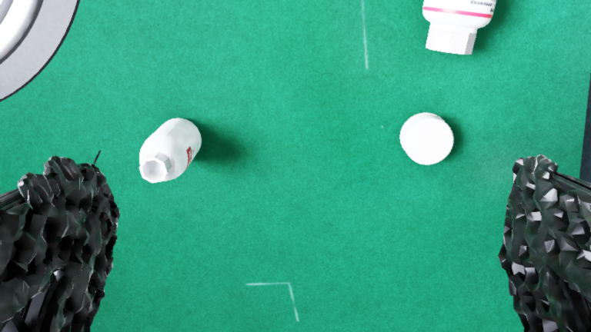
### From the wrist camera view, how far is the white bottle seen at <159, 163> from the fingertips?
7.1 inches.

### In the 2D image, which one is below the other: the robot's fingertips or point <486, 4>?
The robot's fingertips.

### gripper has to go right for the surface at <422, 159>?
Yep.

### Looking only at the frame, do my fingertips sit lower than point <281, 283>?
Nope.

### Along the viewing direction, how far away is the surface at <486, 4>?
9.1 inches.

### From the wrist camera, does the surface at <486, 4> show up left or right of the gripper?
Right.

